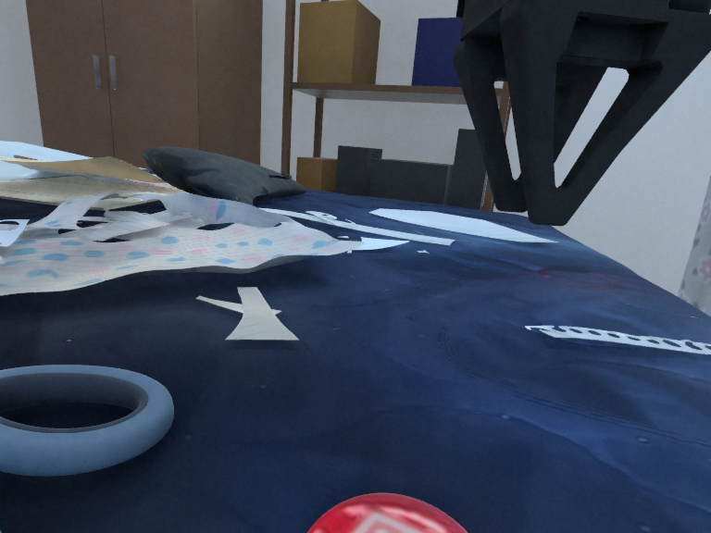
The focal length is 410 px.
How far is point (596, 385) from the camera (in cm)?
16.2
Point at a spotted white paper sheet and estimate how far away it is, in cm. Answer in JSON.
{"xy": [218, 249], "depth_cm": 28.6}
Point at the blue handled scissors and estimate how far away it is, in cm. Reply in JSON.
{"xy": [54, 458], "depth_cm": 9.2}
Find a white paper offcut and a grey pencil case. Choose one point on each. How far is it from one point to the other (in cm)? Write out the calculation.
White paper offcut: pixel (482, 227), depth ≈ 49.5 cm
Grey pencil case: pixel (203, 172), depth ≈ 49.7 cm
Offset across the image ≈ 34.2 cm
Depth offset = 49.7 - 49.5 = 0.2 cm
Distance = √(offset across the image² + depth offset²) = √(34.2² + 0.2²) = 34.2 cm
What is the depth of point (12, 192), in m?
0.452
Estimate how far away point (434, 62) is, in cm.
162.5
